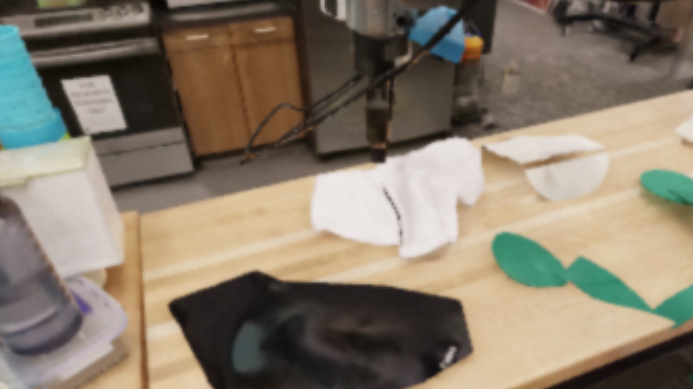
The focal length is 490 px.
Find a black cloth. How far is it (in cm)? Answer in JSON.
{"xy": [264, 321], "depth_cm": 68.4}
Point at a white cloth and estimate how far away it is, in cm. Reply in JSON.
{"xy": [373, 212], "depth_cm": 88.1}
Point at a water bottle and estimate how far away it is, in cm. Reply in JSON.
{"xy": [17, 304], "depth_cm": 53.6}
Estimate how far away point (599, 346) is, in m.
0.652
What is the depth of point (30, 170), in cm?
61.7
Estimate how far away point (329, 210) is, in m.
0.874
